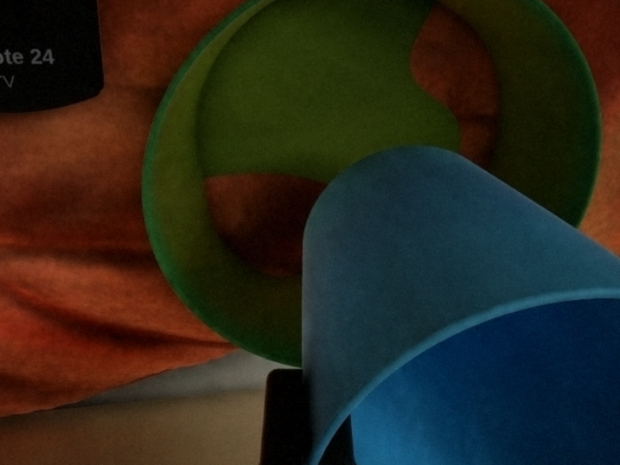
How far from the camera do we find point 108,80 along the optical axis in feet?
0.614

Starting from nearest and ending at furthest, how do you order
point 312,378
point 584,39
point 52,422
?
point 312,378 < point 584,39 < point 52,422

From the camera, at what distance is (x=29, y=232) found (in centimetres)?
19.2

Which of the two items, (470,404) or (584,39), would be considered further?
(584,39)

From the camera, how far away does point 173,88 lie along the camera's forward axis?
13.7 centimetres

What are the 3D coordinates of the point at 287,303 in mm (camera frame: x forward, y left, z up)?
(203, 7, -24)

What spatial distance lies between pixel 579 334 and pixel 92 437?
19.5 centimetres

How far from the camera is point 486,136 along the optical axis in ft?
0.661

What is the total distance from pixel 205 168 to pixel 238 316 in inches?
1.92

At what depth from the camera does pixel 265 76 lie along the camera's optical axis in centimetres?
18.3

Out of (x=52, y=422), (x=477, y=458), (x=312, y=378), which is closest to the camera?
(x=312, y=378)

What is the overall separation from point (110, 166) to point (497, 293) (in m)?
0.147

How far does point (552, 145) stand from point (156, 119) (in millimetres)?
113

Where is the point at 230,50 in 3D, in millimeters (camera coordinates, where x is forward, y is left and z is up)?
(177, 23, 53)

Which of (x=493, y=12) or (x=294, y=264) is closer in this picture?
(x=493, y=12)

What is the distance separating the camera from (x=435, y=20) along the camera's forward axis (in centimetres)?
18.0

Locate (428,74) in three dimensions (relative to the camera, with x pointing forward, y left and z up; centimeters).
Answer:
(18.9, -3.7, 4.9)

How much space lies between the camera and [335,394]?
8.9 centimetres

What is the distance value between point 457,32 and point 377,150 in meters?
0.044

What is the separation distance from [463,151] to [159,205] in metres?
0.103

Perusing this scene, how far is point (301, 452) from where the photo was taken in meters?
0.090

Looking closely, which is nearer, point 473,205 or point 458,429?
point 473,205

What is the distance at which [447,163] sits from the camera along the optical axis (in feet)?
0.454
